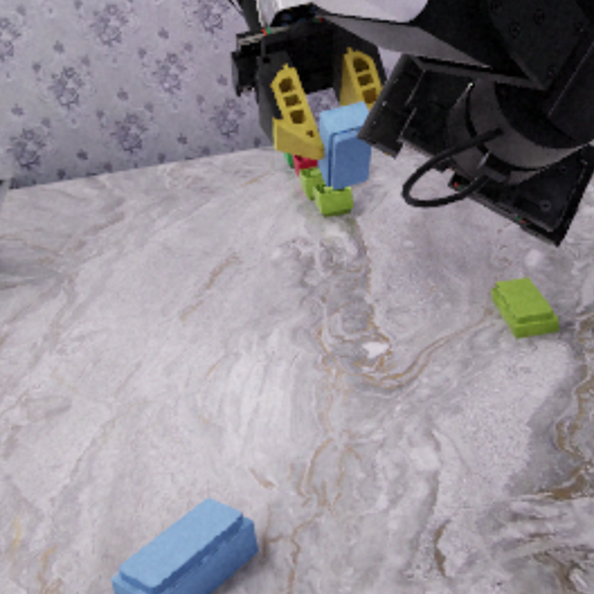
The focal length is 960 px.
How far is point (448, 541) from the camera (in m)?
0.482
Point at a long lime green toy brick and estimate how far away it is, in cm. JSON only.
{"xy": [527, 322], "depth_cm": 66.5}
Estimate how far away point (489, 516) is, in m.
0.497
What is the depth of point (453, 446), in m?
0.556
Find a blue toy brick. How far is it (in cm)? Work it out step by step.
Position in the image: (176, 561)
Opposite edges: (159, 535), (210, 593)
Apparent size = √((210 − 159)² + (593 − 535)²) = 77 px
Physical size ≈ 3.7 cm
Depth = focal length × physical size / apparent size = 960 × 3.7 / 77 = 46.1 cm
